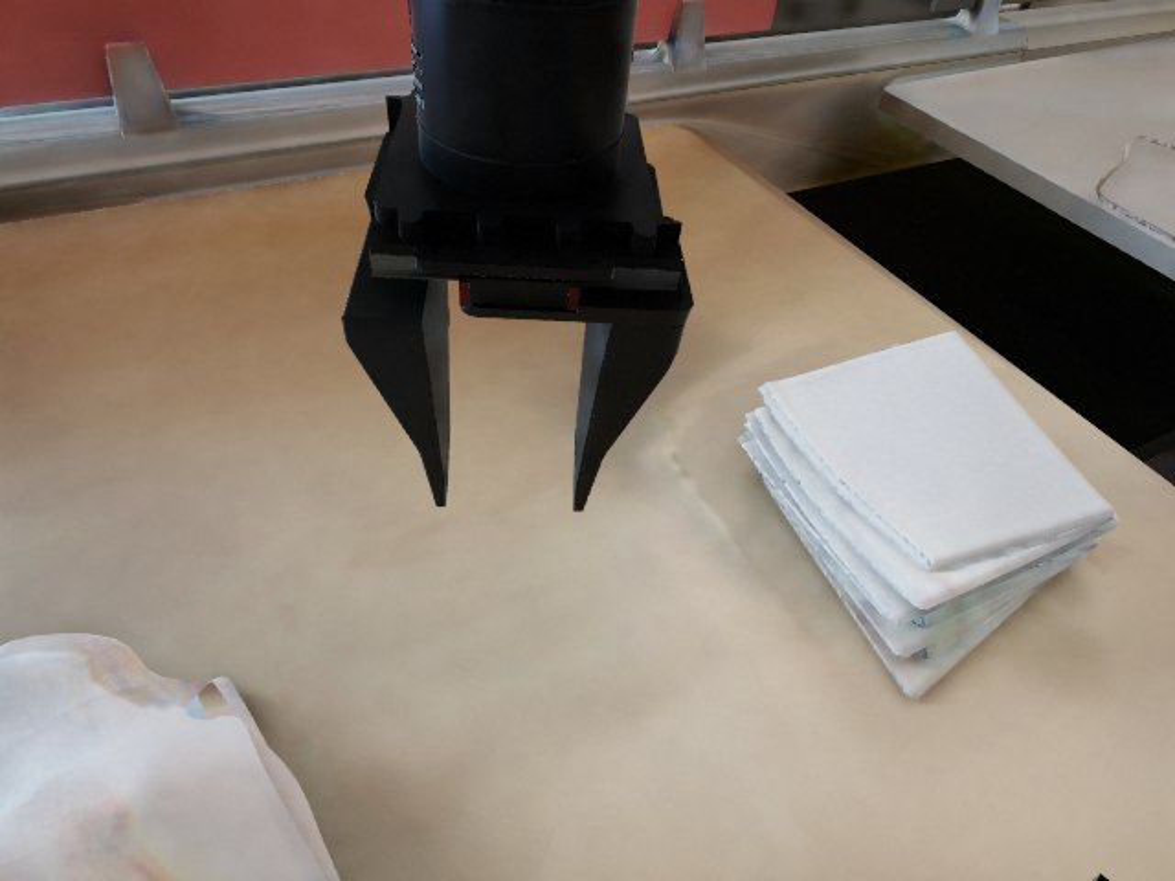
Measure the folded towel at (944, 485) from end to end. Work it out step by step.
Physical size ~ 15.8 cm
Endpoints: (837, 363), (1016, 567)
Size in pixels = sqrt((1016 - 837)**2 + (567 - 363)**2) = 271 px
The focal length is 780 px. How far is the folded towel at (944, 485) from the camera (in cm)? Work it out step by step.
Distance = focal length * physical size / size in pixels = 780 * 15.8 / 271 = 45.5 cm
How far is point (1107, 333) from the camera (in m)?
0.930
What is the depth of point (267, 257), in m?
0.690
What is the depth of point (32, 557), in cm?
45.2
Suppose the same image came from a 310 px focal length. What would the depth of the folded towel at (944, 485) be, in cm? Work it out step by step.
Distance = focal length * physical size / size in pixels = 310 * 15.8 / 271 = 18.1 cm
